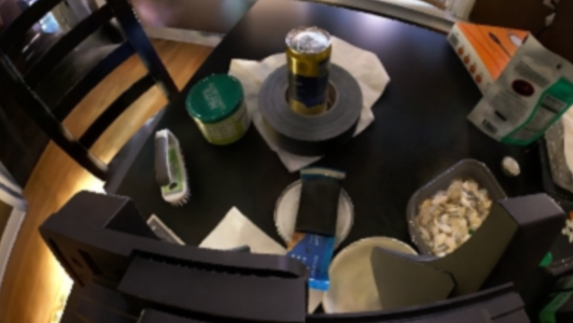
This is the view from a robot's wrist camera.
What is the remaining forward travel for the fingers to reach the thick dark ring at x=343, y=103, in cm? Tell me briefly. Still 25.4 cm.
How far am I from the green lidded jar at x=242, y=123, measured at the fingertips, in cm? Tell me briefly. 26.9 cm from the fingertips.
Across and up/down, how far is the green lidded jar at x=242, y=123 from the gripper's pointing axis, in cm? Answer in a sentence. It's 10.2 cm left and 1.7 cm down in the gripper's frame.
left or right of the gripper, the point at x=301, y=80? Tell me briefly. Left, as far as I can tell.
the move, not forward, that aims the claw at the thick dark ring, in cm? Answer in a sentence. That's 4.6 cm right and 1.1 cm up.
